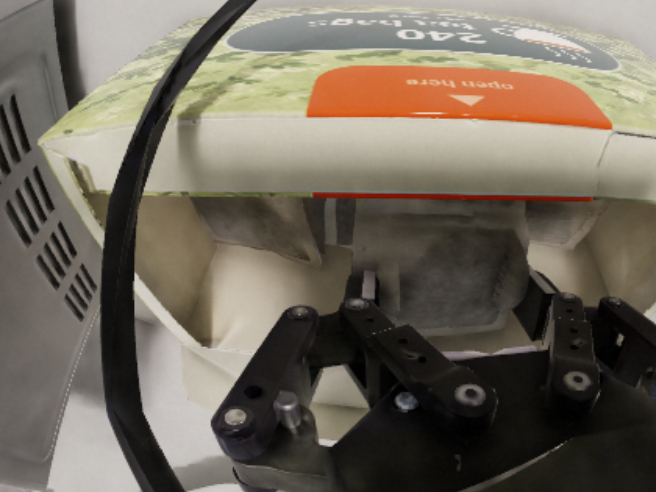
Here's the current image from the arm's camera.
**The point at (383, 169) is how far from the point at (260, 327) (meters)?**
0.137m.

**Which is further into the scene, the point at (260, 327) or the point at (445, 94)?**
The point at (260, 327).

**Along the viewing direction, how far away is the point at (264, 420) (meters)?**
0.072m.

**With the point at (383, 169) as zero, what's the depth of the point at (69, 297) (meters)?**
0.157m.

